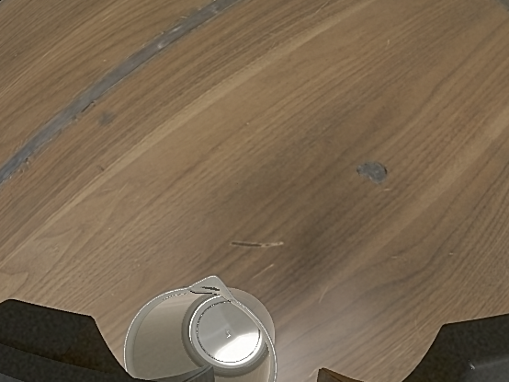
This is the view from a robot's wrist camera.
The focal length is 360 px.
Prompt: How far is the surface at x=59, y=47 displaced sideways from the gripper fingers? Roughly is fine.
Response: That's 23 cm left.

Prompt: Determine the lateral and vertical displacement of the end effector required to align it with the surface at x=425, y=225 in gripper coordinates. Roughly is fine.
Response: Move the gripper 12 cm right and 1 cm up.

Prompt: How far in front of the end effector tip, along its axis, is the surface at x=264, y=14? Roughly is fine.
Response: 24 cm ahead.

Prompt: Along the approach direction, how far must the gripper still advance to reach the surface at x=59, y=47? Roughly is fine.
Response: Still 24 cm.

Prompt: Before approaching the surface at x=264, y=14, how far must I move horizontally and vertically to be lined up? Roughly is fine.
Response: About 1 cm left and 17 cm up.

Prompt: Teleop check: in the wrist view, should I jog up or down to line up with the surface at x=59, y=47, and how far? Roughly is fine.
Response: Moving 15 cm up aligns it.

